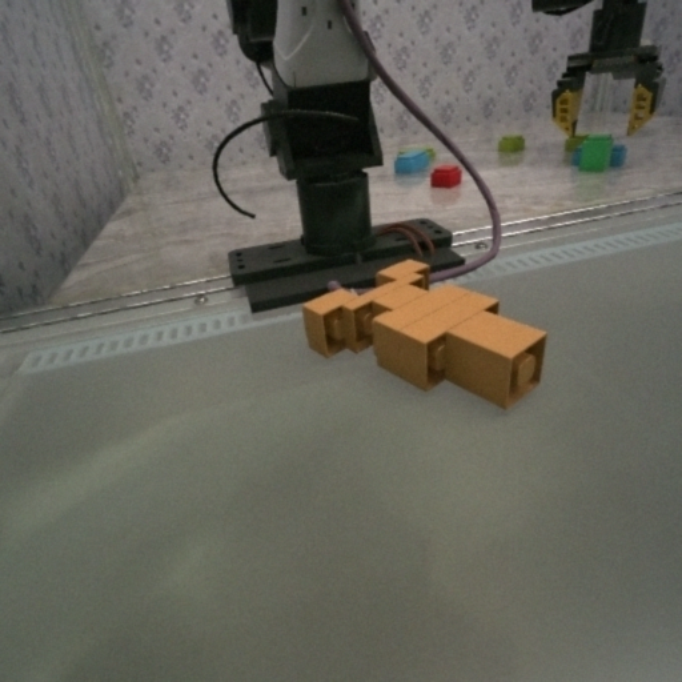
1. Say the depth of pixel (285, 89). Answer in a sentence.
Seen from the camera, pixel (285, 89) lies at a depth of 33.7 cm.
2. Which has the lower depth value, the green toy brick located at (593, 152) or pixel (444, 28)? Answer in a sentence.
Between the green toy brick located at (593, 152) and pixel (444, 28), the one that comes first in depth is the green toy brick located at (593, 152).
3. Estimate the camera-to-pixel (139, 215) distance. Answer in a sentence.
The depth of pixel (139, 215) is 68.3 cm.
